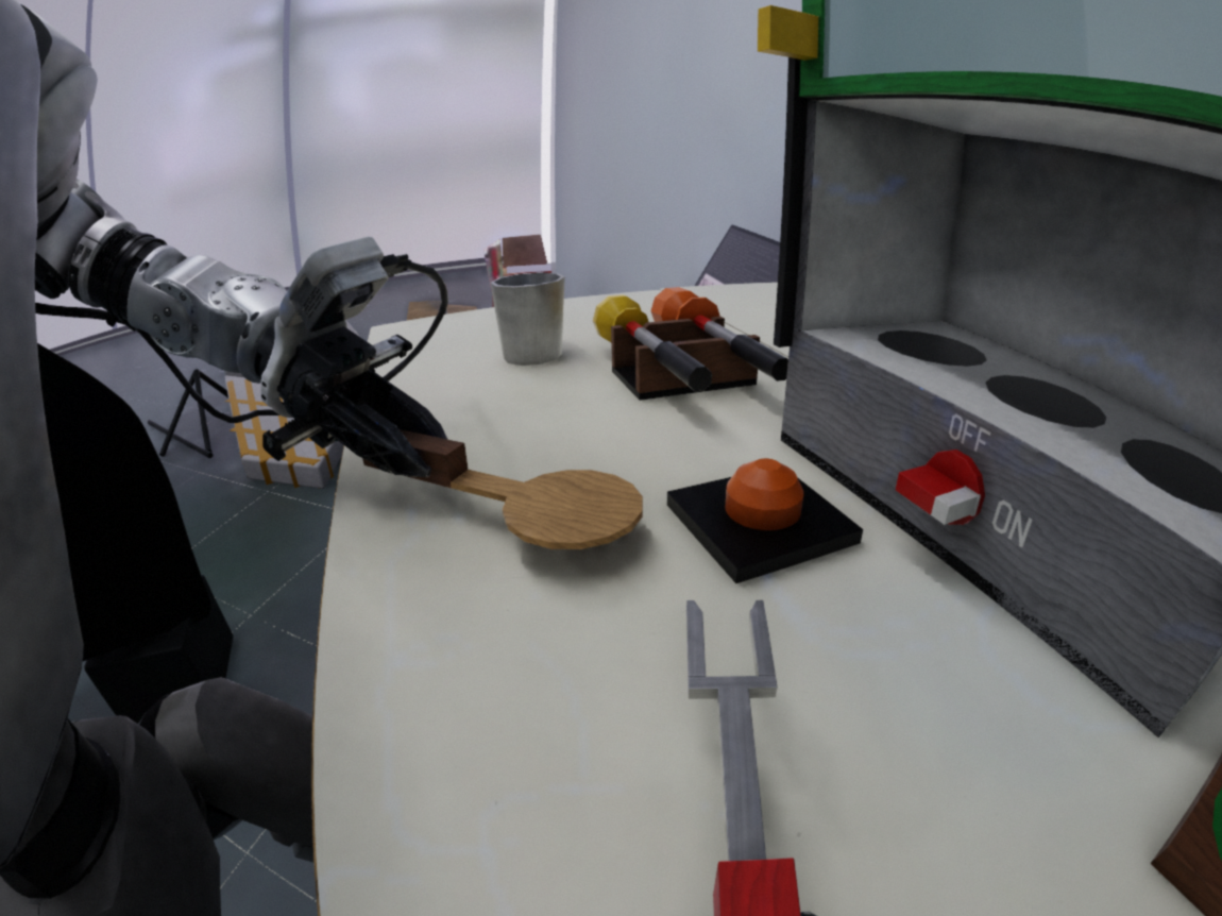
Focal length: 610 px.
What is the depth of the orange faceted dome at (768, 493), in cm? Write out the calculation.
Physical size ≈ 3.9 cm
Edges: (725, 491), (803, 496)
Size in the image = sqrt((803 - 725)^2 + (496 - 491)^2) = 78 px
Depth = focal length * physical size / size in the image = 610 * 3.9 / 78 = 30.5 cm
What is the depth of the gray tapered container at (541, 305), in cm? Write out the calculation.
Physical size ≈ 6.1 cm
Edges: (497, 321), (563, 316)
Size in the image = sqrt((563 - 497)^2 + (321 - 316)^2) = 66 px
Depth = focal length * physical size / size in the image = 610 * 6.1 / 66 = 56.4 cm
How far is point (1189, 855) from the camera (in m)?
0.128
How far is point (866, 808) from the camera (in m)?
0.178
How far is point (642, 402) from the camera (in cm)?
46.8
